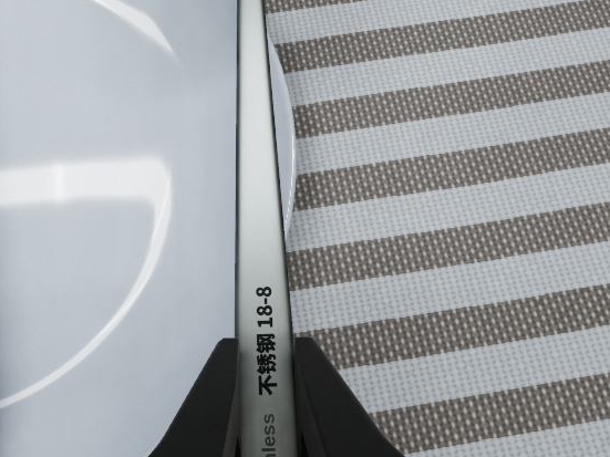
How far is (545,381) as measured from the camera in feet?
0.592

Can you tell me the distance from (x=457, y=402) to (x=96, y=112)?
13.1cm

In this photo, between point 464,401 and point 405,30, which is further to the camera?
point 405,30

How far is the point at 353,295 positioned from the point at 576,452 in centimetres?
6.8

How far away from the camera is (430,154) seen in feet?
0.642

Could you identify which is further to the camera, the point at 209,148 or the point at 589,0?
the point at 589,0

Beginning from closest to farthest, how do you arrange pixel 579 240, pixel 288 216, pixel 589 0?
pixel 288 216 < pixel 579 240 < pixel 589 0

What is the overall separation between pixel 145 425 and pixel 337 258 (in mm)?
68

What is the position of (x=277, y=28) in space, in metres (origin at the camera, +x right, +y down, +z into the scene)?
(-0.009, -0.066, 0.204)

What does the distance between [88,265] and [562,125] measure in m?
0.148

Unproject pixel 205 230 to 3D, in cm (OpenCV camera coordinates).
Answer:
(-2.8, 0.0, 17.7)

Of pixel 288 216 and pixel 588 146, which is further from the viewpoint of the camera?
pixel 588 146

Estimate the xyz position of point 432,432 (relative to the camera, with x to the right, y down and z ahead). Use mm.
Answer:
(32, 52, 174)

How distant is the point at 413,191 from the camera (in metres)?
0.192

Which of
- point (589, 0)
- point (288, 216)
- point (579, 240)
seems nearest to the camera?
point (288, 216)

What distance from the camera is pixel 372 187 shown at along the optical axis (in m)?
0.191

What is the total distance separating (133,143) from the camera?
0.185m

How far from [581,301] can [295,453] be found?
11.2cm

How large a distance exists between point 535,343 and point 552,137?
6.3 centimetres

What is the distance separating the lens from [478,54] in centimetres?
20.7

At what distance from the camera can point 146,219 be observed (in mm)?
179

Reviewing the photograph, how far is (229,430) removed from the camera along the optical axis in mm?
81

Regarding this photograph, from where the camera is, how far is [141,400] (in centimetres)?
15.9
